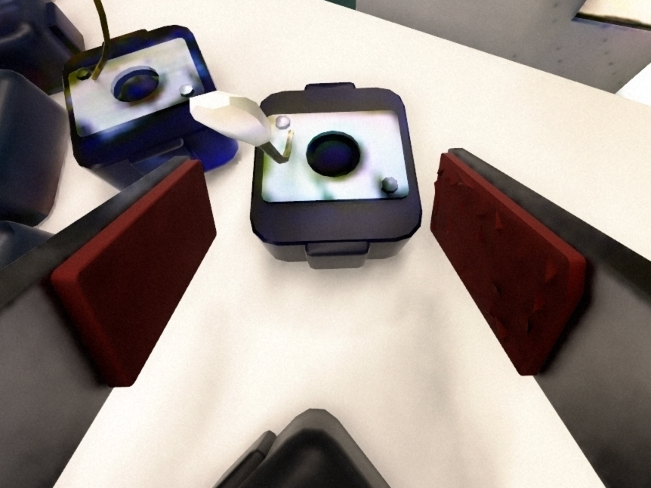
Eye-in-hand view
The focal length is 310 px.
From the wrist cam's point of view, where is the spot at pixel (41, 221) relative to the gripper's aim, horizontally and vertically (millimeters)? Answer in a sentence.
To line the gripper up with the spot at pixel (41, 221), it should move 99 mm left and 21 mm down.
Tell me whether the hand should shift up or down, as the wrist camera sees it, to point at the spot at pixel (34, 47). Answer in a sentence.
In the camera picture, the jaws need to travel toward the spot at pixel (34, 47) by going up.
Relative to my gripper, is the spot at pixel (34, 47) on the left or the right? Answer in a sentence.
With respect to the fingers, the spot at pixel (34, 47) is located on the left.
